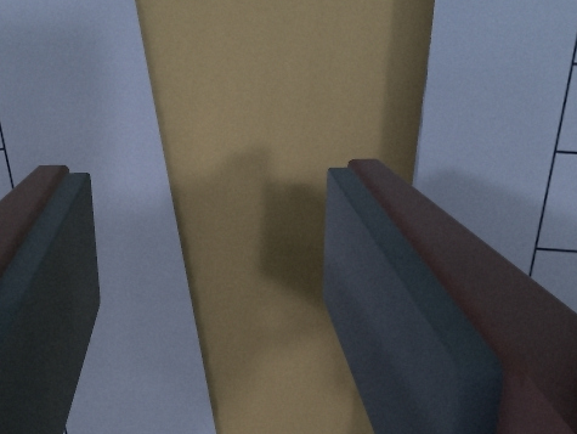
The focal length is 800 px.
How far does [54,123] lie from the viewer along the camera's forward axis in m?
0.17

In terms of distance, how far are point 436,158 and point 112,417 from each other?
9.1 centimetres

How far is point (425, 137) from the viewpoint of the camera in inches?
5.83

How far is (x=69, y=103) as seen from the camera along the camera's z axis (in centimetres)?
16.5

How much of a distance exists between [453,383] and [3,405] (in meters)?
0.03

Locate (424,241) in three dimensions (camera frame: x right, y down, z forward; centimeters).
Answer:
(1.3, 0.2, 7.7)

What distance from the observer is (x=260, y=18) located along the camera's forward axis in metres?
0.16

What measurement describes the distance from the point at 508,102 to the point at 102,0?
0.08 m

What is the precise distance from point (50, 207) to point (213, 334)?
9.0 cm

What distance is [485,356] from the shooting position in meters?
0.06

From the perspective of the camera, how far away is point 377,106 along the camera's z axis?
166 millimetres

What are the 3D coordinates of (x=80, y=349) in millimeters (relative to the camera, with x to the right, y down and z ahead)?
(-25, 16, 92)

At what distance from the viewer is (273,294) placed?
0.567 feet

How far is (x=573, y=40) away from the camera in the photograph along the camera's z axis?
0.476ft

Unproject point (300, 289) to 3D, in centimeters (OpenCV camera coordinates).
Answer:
(0.2, 1.6, 17.2)

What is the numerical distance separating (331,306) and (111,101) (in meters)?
0.08

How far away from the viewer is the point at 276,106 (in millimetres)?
167
